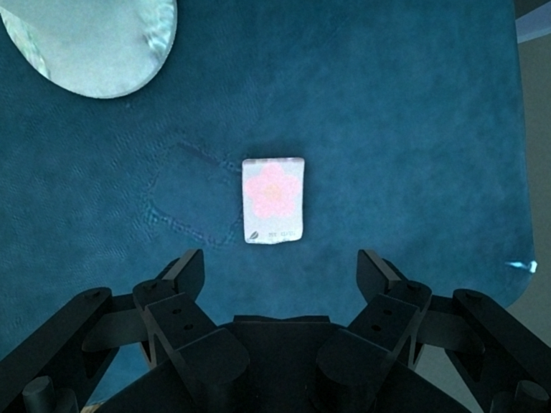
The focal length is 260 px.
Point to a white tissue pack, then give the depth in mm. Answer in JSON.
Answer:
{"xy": [270, 210], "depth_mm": 242}

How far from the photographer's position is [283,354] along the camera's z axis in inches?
2.70

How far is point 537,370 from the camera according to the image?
0.205ft

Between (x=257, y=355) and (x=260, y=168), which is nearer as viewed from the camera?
(x=257, y=355)

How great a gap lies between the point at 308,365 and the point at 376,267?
67 millimetres

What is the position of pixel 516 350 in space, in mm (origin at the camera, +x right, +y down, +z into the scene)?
(63, 38, 69)

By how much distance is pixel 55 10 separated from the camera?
0.559 feet

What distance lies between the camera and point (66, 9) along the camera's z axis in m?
0.173

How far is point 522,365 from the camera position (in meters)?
0.064

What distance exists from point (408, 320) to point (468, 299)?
3.6 centimetres

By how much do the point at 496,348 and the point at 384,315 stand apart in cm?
3.1

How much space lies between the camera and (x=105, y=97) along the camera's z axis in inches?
9.35

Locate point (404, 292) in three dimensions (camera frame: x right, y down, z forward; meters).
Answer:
(0.047, 0.032, 0.096)

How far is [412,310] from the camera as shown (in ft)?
0.254

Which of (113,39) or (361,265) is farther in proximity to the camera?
(113,39)

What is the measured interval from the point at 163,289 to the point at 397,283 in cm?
9.0

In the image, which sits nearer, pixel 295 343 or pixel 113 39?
pixel 295 343

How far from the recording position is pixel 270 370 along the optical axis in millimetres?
64
